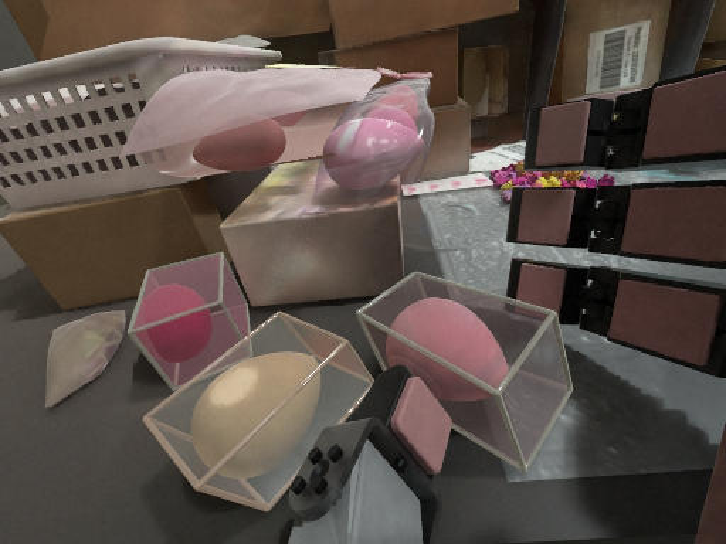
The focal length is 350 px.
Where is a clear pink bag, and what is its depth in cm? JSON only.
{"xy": [240, 115], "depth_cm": 17.6}
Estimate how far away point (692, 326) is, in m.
0.114
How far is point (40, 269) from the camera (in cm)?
26.4
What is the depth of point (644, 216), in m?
0.126
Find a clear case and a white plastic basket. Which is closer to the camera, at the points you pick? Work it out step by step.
Clear case: pixel (465, 364), depth: about 12.2 cm
White plastic basket: pixel (84, 65), depth: about 19.9 cm
Compare the depths: 12.2 < 19.9
Closer to the camera: clear case
